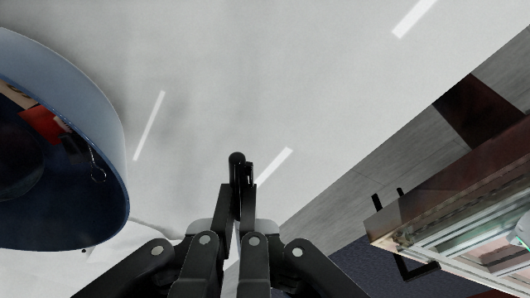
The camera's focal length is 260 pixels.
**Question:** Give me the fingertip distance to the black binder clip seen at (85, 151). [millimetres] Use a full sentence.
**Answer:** From the end effector fingertips to the black binder clip seen at (85, 151) it is 128 millimetres.

